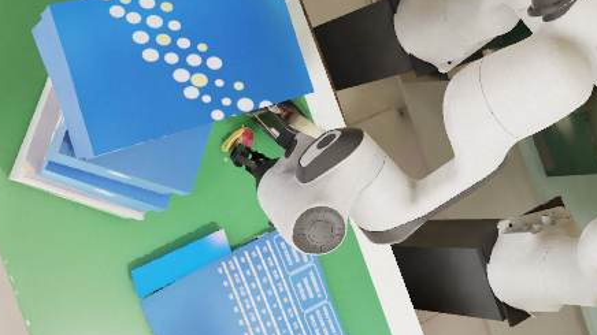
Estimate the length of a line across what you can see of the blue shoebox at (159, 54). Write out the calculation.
True size ≈ 31.2 cm
Opposite edges: (53, 86), (289, 16)
Size in the image = √((289 − 53)² + (86 − 16)²) = 246 px
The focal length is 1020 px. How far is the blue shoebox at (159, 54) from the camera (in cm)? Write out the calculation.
Distance = focal length × true size ÷ size in the image = 1020 × 31.2 ÷ 246 = 129.4 cm
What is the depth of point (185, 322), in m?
1.667
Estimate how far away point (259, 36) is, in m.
1.315
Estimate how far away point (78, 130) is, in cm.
122.9
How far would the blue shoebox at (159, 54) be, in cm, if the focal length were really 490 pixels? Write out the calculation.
Distance = focal length × true size ÷ size in the image = 490 × 31.2 ÷ 246 = 62.1 cm
